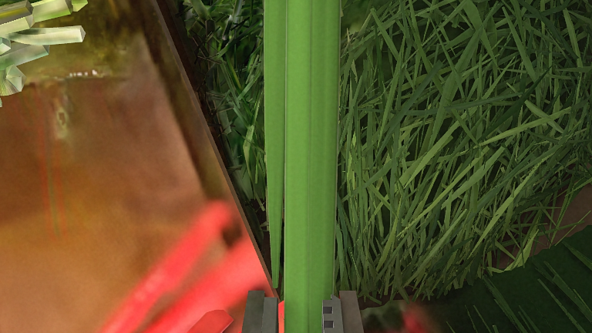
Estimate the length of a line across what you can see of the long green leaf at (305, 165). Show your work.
True span ≈ 1.5 cm
Opposite edges: (266, 165), (337, 166)
Span in pixels = √((337 − 266)² + (166 − 165)²) = 71 px
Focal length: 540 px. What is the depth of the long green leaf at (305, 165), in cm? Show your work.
Depth = focal length × true span ÷ span in pixels = 540 × 1.5 ÷ 71 = 11.4 cm
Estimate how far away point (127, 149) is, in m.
0.26
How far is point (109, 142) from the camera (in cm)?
25.9
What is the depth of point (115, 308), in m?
0.28
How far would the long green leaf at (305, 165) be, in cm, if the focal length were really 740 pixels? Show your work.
Depth = focal length × true span ÷ span in pixels = 740 × 1.5 ÷ 71 = 15.6 cm
